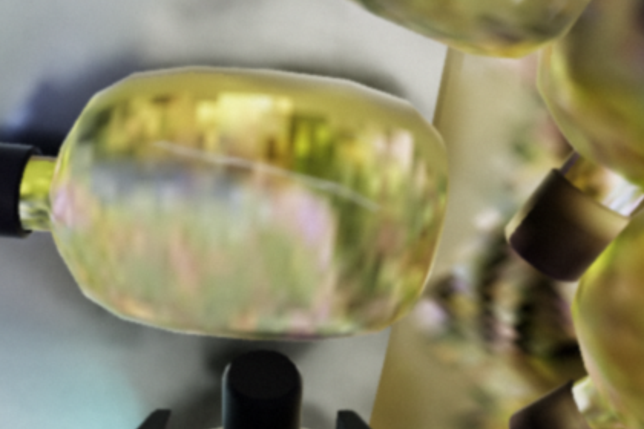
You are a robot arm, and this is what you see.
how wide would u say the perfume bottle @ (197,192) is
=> 1.7 inches
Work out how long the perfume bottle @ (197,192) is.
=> 2.5 inches
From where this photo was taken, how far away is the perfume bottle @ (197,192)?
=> 3.5 inches
